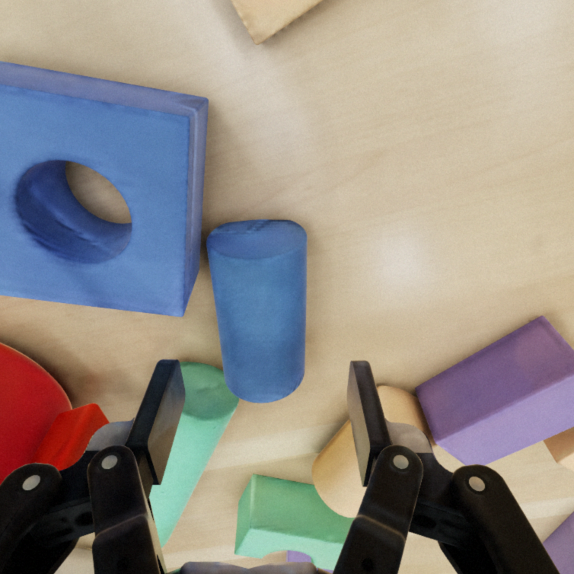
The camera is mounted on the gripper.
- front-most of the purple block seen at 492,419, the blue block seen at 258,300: the blue block
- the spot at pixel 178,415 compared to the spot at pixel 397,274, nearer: the spot at pixel 178,415
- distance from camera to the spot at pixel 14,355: 205 mm
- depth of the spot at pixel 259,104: 150 mm
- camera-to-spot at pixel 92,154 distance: 124 mm
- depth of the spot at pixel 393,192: 169 mm
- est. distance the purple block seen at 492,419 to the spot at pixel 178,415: 146 mm
